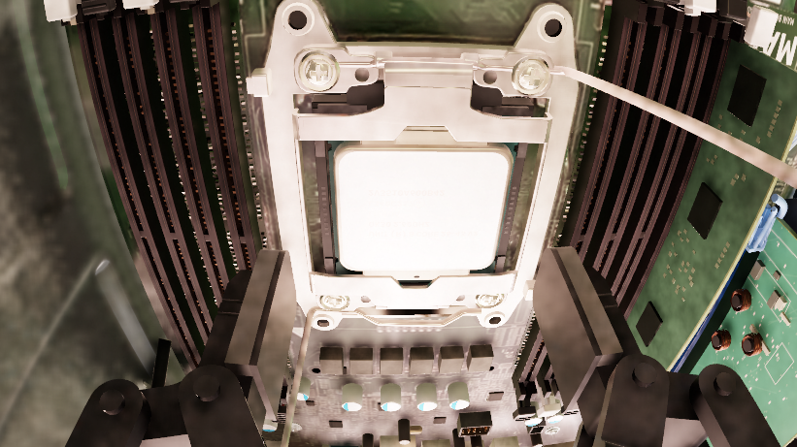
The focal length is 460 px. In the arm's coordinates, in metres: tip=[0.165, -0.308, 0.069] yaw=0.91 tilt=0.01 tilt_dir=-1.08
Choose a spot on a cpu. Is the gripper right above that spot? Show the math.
Cpu: pixel (453, 190)
Where the gripper would land: (417, 263)
Offset right in the image: about 0.009 m
Offset up in the image: about 0.023 m
Image right, in the arm's axes = (cos(yaw), sin(yaw)) = (cos(0.91), sin(0.91)) = (0.614, 0.790)
Image up, in the arm's axes = (-sin(yaw), cos(yaw)) = (-0.790, 0.614)
Move = offset right * image right + offset up * image up = 0.009 * (0.614, 0.790) + 0.023 * (-0.790, 0.614) = (-0.013, 0.021) m
New position = tip + move = (0.165, -0.308) + (-0.013, 0.021) = (0.152, -0.287) m
Length of the move = sqrt((-0.013)^2 + 0.021^2) = 0.025 m
Lined up (within 0.02 m)? 0.025 >= 0.02, so no
